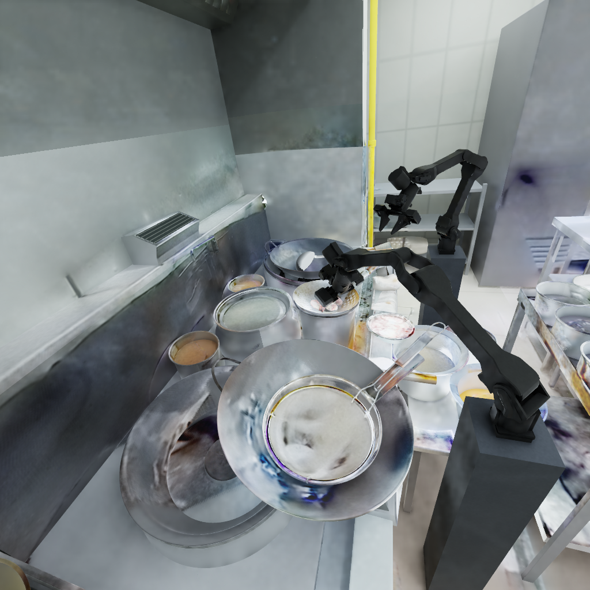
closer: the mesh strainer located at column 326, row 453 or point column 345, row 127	the mesh strainer located at column 326, row 453
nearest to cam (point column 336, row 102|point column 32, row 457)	point column 32, row 457
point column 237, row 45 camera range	4.7ft
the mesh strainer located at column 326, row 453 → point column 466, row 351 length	2.4ft
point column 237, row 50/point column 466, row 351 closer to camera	point column 466, row 351
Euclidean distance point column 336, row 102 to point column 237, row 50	1.8ft
